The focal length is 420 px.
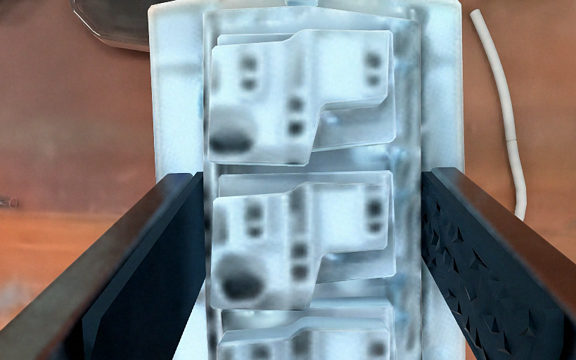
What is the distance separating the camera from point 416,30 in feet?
0.29

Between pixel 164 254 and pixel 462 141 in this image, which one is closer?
pixel 164 254

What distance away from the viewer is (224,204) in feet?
0.25

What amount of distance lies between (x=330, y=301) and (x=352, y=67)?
0.152ft

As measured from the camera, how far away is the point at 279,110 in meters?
0.08

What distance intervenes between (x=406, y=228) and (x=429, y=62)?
0.04 meters

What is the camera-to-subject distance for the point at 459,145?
0.321ft

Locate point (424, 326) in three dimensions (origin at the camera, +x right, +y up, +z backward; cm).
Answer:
(3.3, -3.6, -9.8)

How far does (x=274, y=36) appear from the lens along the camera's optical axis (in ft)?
0.27

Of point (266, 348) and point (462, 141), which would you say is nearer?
point (266, 348)

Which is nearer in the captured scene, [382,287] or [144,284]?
[144,284]

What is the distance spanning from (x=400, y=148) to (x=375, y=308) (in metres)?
0.03

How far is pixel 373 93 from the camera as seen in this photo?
75 mm

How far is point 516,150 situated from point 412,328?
0.297 ft

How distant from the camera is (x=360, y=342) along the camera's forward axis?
74 millimetres

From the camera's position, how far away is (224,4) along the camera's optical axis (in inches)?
3.97

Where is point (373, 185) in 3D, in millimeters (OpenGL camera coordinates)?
(15, -1, -75)

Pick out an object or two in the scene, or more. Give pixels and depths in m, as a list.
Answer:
- white electrical fitting (287, 357): 0.075 m
- white wire (480, 26): 0.149 m
